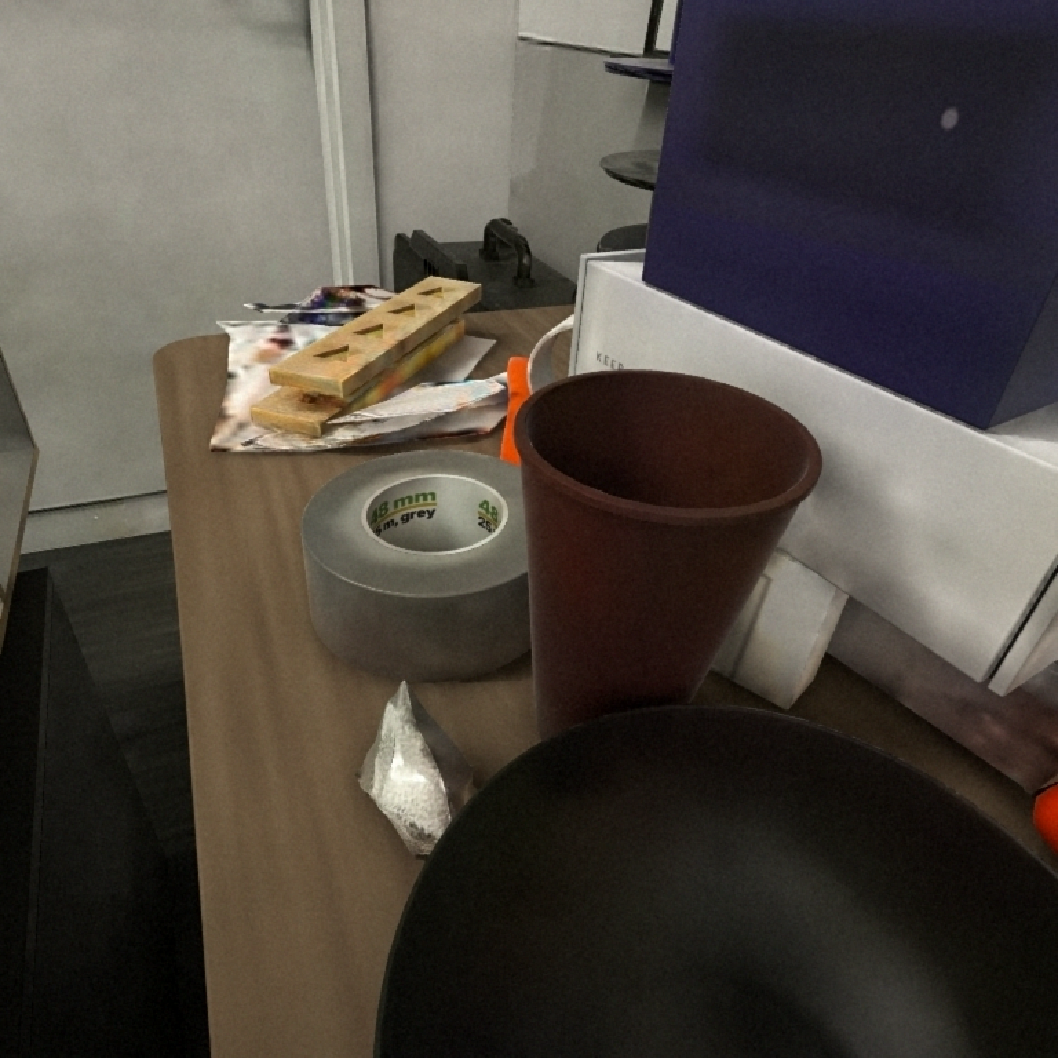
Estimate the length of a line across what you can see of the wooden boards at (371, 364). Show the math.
Actual size ≈ 5.5 cm
Edge pixels: (348, 323), (388, 393)
Apparent size = √((388 − 348)² + (393 − 323)²) = 81 px
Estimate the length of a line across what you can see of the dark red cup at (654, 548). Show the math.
Actual size ≈ 7.3 cm
Edge pixels: (527, 559), (780, 538)
Apparent size = √((780 − 527)² + (559 − 538)²) = 254 px
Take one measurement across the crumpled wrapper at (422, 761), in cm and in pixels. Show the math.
Actual size ≈ 3.2 cm
Edge pixels: (372, 800), (451, 740)
Apparent size = √((451 − 372)² + (800 − 740)²) = 99 px
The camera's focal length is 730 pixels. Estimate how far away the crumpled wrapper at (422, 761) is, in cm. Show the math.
Depth = focal length × actual size ÷ apparent size = 730 × 3.2 ÷ 99 = 23.6 cm
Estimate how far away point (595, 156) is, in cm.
115.2
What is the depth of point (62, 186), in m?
1.287
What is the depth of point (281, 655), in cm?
31.7
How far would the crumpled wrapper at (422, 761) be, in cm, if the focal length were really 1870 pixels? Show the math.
Depth = focal length × actual size ÷ apparent size = 1870 × 3.2 ÷ 99 = 60.4 cm
